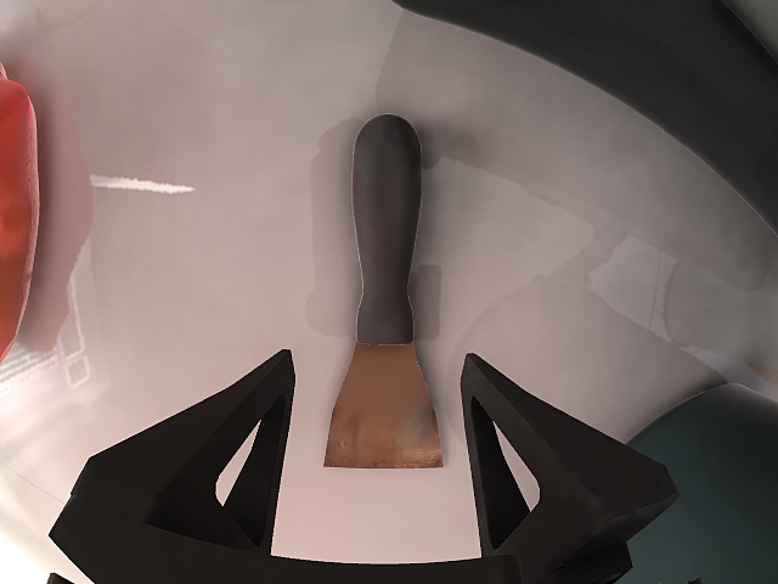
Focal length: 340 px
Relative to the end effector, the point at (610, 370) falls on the right.
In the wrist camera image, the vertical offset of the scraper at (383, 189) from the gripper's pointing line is 5 centimeters up.
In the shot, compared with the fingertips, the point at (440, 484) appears lower.
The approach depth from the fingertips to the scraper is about 6 centimeters.
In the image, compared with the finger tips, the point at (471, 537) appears lower.
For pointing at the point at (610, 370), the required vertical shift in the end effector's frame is down.
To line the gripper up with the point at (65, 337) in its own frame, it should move 24 centimeters left and 4 centimeters down.
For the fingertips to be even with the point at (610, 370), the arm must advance 5 centimeters.
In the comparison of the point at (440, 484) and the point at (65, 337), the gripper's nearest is the point at (440, 484).
